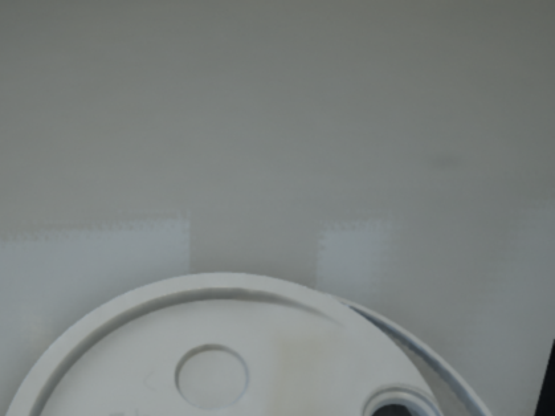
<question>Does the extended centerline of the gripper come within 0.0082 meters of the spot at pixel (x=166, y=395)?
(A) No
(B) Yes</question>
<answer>(A)</answer>
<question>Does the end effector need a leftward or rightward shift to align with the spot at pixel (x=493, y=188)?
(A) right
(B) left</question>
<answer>(A)</answer>
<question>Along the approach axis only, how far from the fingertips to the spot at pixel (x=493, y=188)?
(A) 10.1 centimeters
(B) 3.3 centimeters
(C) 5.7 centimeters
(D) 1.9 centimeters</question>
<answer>(A)</answer>
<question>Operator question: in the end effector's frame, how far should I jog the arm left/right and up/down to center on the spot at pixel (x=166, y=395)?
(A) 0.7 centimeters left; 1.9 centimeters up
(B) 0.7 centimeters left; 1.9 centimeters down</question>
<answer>(B)</answer>
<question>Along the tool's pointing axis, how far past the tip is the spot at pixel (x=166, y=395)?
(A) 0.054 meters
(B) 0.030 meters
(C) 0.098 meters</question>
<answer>(B)</answer>
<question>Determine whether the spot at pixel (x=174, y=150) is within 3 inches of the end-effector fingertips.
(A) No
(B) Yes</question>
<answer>(A)</answer>
